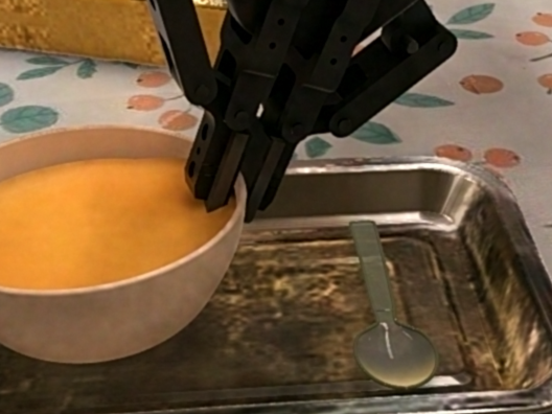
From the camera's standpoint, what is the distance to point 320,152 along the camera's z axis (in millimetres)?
603

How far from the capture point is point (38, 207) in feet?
1.55

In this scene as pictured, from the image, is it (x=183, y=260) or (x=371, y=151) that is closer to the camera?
(x=183, y=260)

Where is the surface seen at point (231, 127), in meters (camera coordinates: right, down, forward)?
(-0.016, -0.029, 0.440)

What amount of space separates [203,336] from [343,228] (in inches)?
3.87

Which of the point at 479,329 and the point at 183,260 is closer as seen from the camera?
the point at 183,260

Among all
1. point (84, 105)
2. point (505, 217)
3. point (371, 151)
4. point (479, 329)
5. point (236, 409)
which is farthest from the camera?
point (84, 105)

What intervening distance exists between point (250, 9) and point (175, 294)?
0.10m

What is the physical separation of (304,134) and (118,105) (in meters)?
0.22

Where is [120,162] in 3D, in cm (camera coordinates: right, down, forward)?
(-6.3, -1.8, 49.8)

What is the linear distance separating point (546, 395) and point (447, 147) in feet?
0.71

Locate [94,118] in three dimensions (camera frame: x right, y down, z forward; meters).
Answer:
(-0.094, -0.046, 0.634)

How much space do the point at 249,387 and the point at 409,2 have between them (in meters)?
0.15

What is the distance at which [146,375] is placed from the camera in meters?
0.45

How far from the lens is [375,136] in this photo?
0.62m

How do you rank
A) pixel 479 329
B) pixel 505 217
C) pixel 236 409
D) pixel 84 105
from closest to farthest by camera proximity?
pixel 236 409 → pixel 479 329 → pixel 505 217 → pixel 84 105

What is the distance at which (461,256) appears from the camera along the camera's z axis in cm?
51.9

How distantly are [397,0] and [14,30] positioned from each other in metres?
0.33

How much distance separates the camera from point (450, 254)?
0.52m

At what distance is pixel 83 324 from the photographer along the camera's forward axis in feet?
1.34

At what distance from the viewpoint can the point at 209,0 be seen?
26.19 inches

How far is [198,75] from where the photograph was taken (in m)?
0.42

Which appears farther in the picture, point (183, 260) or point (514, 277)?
point (514, 277)
